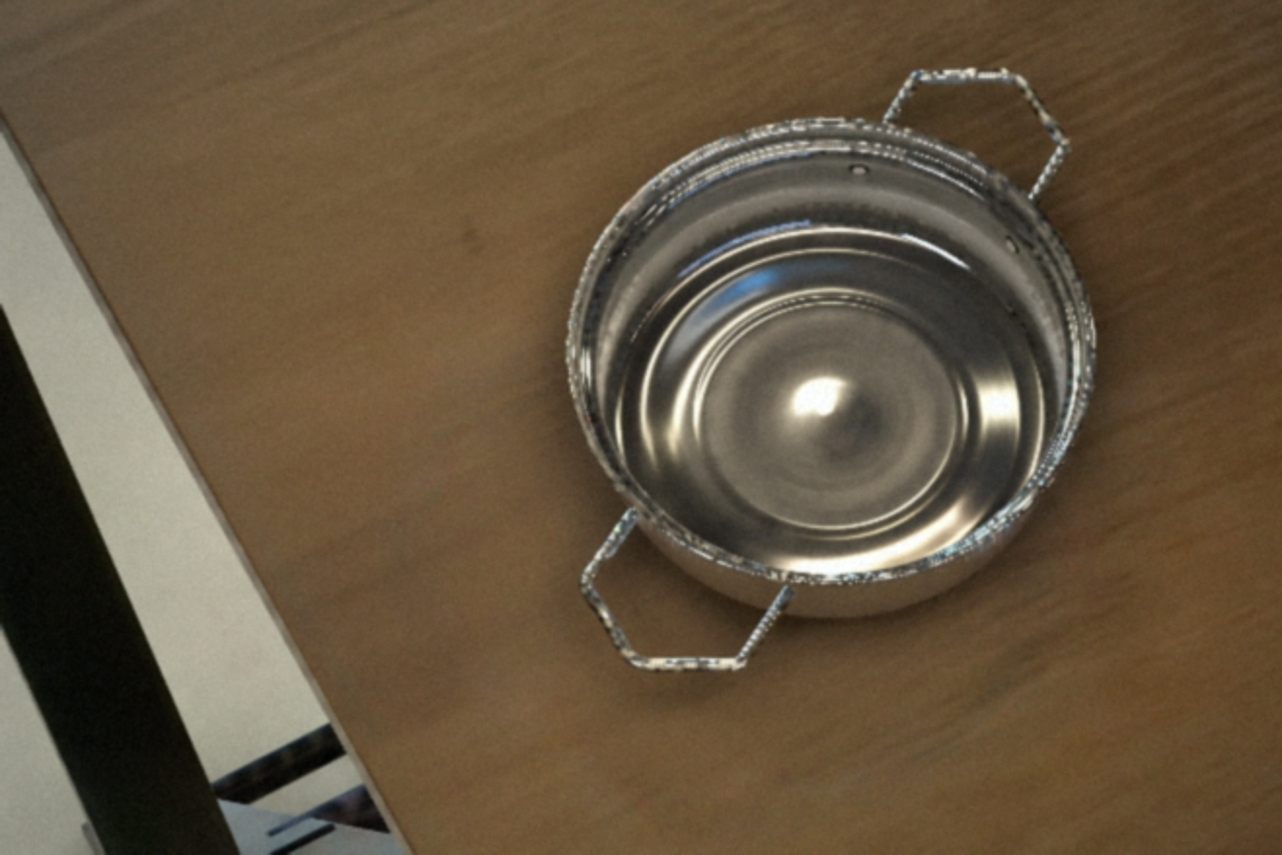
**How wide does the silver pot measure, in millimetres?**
99

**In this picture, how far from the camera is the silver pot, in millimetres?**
953

